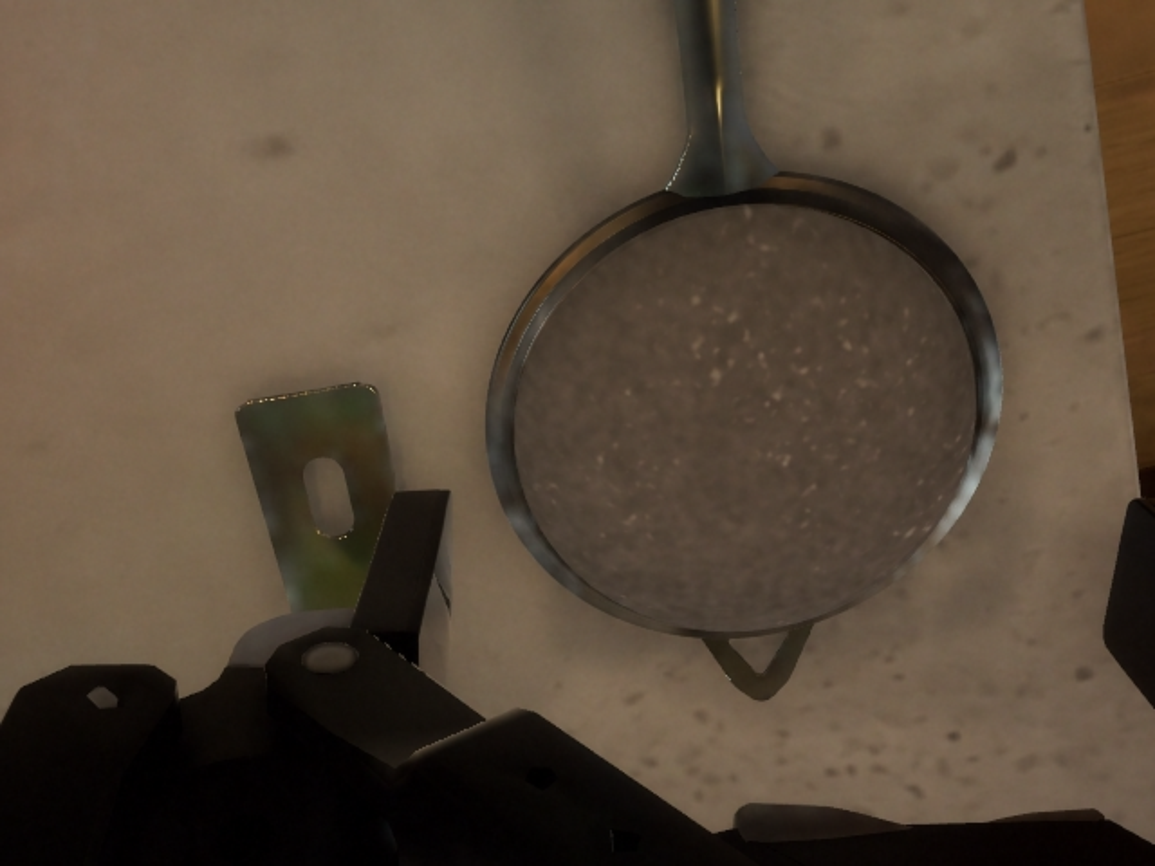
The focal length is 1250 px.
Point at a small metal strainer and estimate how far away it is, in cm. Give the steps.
Position in the image: (773, 488)
Endpoints: (632, 623), (854, 186)
Apparent span = sqrt((854 - 632)^2 + (623 - 186)^2) = 490 px
Actual span ≈ 7.3 cm
Distance from the camera = focal length * actual span / apparent span = 1250 * 7.3 / 490 = 18.6 cm
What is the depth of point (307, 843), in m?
0.114
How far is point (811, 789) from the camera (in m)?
0.217
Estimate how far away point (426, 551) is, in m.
0.140
